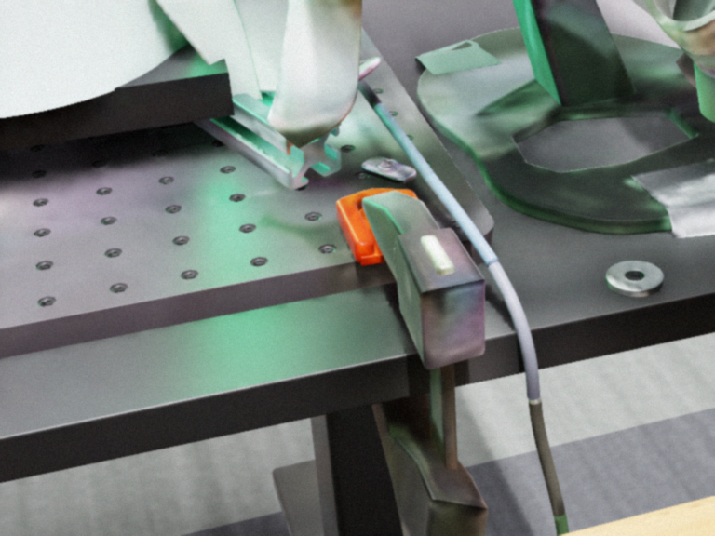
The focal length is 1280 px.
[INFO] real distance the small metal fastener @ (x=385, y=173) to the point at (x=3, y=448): 18.6 cm
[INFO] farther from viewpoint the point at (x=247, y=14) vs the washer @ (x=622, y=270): the point at (x=247, y=14)
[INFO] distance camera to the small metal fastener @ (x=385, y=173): 51.0 cm
